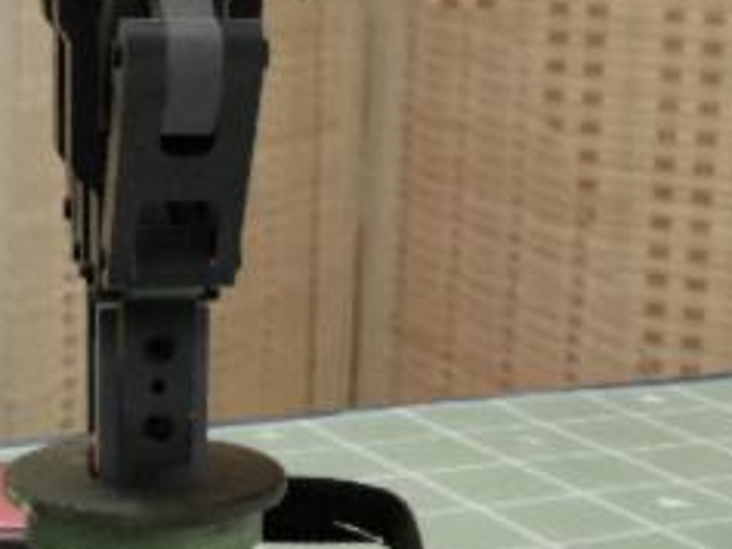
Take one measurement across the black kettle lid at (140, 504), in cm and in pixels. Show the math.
Real size ≈ 5.3 cm
Opposite edges: (6, 501), (271, 508)
Apparent size = √((271 - 6)² + (508 - 501)²) = 265 px
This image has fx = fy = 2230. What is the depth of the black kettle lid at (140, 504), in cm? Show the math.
Depth = focal length · real size / apparent size = 2230 · 5.3 / 265 = 44.6 cm
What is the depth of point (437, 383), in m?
1.379
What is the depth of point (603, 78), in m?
1.295
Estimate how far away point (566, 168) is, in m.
1.314
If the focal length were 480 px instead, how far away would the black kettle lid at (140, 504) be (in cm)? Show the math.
Depth = focal length · real size / apparent size = 480 · 5.3 / 265 = 9.6 cm
